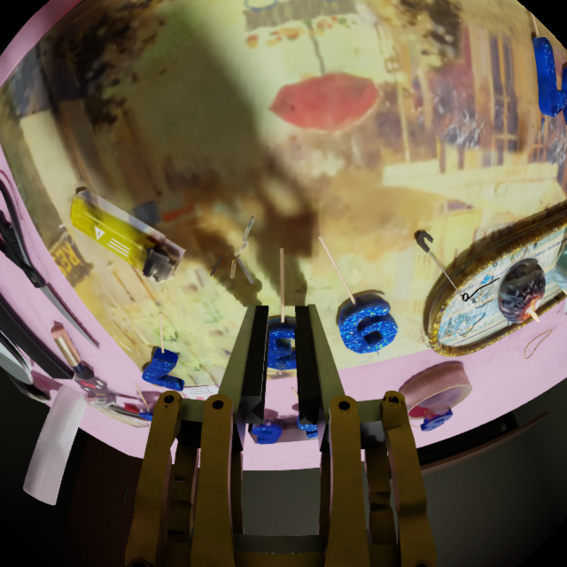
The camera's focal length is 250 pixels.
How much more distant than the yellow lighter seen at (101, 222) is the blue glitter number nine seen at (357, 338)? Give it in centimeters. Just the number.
5.6
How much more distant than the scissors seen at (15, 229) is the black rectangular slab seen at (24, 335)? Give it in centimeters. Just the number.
7.9
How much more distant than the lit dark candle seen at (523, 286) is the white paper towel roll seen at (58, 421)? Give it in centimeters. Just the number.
11.8
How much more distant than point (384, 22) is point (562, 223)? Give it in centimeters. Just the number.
3.9
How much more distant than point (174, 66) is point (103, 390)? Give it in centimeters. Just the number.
19.2
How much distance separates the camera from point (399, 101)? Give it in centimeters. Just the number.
8.9
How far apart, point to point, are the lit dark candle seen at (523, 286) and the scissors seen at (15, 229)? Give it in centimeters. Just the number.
38.8
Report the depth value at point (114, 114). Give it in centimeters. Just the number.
8.9
